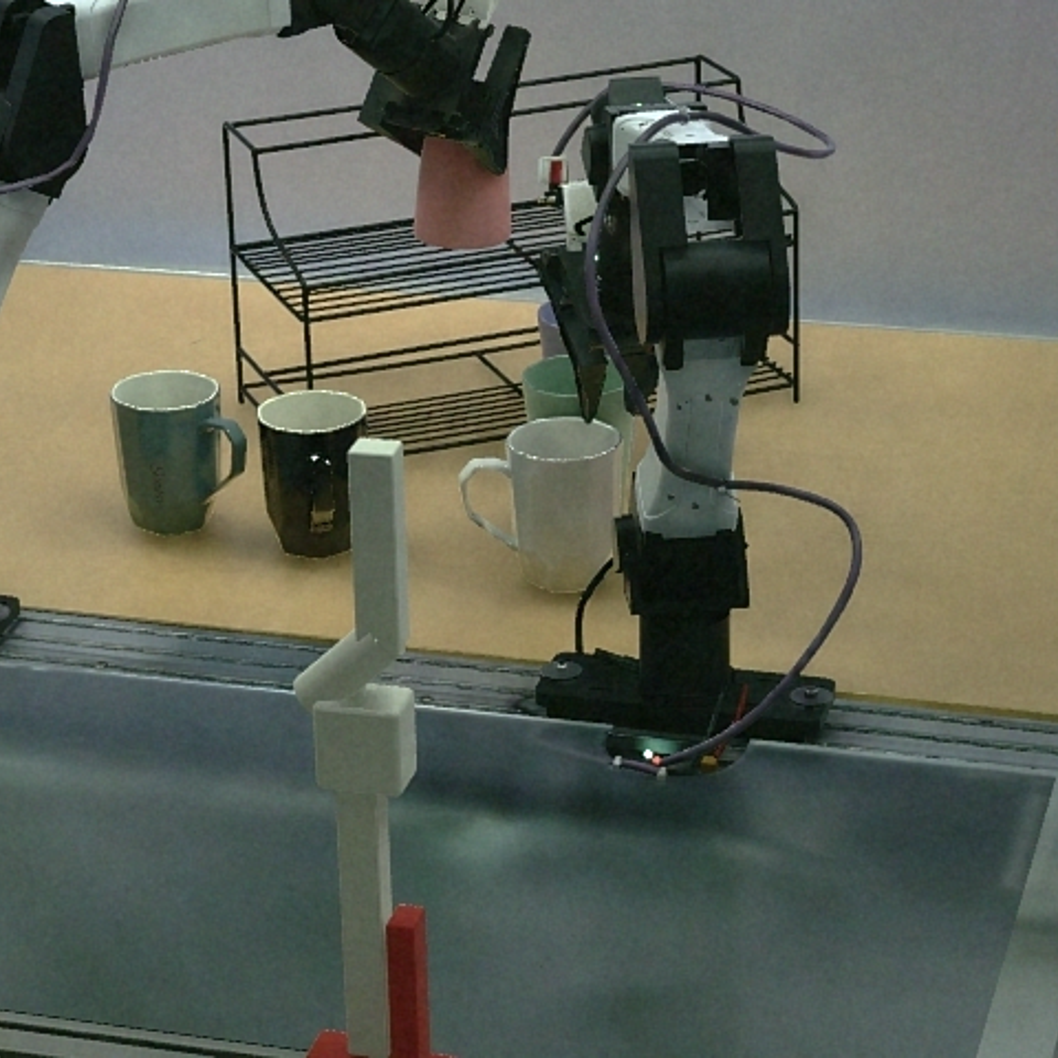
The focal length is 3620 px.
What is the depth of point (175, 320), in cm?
324.4
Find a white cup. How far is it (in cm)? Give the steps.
Pixel: (558, 452)
Edge pixels: (536, 586), (542, 418)
Size in pixels = sqrt((542 - 536)^2 + (586 - 418)^2) = 168 px
Physical size ≈ 12.5 cm
Distance from the camera = focal length * physical size / size in pixels = 3620 * 12.5 / 168 = 269.3 cm
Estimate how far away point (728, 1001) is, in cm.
214.8
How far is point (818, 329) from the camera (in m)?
3.159
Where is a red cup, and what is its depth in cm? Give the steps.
Pixel: (472, 208)
Edge pixels: (417, 192), (509, 192)
Size in pixels = 509 - 417 = 92 px
Physical size ≈ 7.3 cm
Distance from the camera = focal length * physical size / size in pixels = 3620 * 7.3 / 92 = 287.2 cm
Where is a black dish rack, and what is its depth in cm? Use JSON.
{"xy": [276, 241], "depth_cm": 286.6}
